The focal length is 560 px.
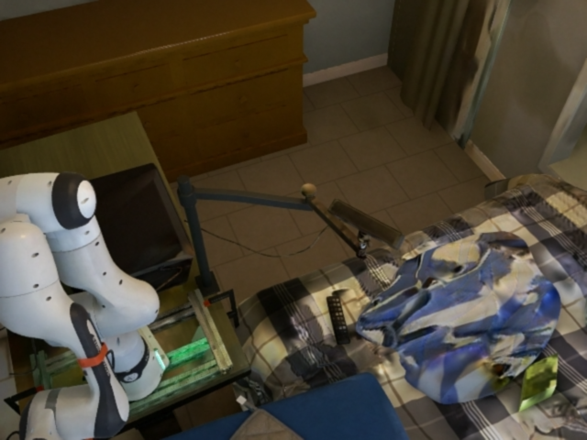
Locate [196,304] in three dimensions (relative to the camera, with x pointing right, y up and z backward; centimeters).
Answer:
(-28.4, -24.9, -163.3)

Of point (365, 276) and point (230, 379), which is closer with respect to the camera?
point (230, 379)

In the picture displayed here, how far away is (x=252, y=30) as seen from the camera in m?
2.558

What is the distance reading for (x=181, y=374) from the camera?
58.96 inches

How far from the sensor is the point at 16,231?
910mm

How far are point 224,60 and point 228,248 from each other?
0.920 meters

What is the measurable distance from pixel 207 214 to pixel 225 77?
28.33 inches

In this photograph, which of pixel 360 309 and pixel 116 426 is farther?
pixel 360 309

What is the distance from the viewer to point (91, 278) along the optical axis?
1131 millimetres

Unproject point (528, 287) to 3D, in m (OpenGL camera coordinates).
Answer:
(0.737, -0.211, -1.741)

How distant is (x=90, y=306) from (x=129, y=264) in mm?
367

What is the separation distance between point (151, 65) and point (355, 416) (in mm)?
1849

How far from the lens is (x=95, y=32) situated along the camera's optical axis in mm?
2519

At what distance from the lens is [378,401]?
1.395 meters

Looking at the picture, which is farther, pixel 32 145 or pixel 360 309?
pixel 32 145

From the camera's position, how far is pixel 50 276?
945 mm

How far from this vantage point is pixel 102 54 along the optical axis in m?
2.410
